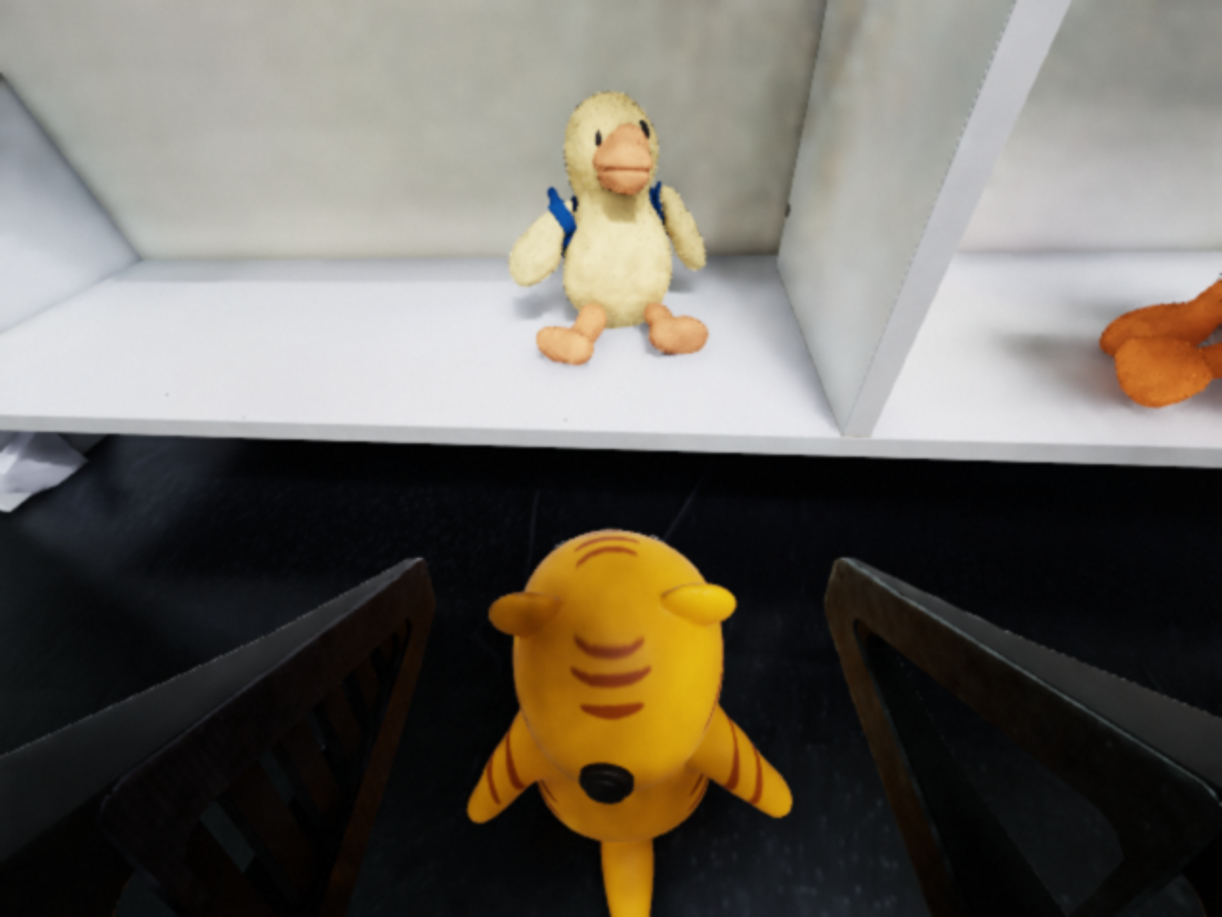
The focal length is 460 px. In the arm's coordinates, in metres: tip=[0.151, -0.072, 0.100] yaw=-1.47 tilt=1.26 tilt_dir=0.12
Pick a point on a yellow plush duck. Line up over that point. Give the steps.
Yellow plush duck: at (604, 163)
Spot straight below the gripper: (631, 606)
Gap right in the image ≈ -0.007 m
Gap up in the image ≈ 0.194 m
Image right, in the arm's axes = (cos(yaw), sin(yaw)) = (cos(-1.47), sin(-1.47)) = (0.101, -0.995)
Image up, in the arm's axes = (-sin(yaw), cos(yaw)) = (0.995, 0.101)
Move = gap right · image right + gap up · image up = -0.007 · (0.101, -0.995) + 0.194 · (0.995, 0.101) = (0.192, 0.027) m
Goal = tip + move = (0.151, -0.072) + (0.192, 0.027) = (0.343, -0.045) m
Length of the move = √(0.192² + 0.027²) = 0.194 m
Lined up before the move (within 0.02 m)? 0.194 ≥ 0.02, so no
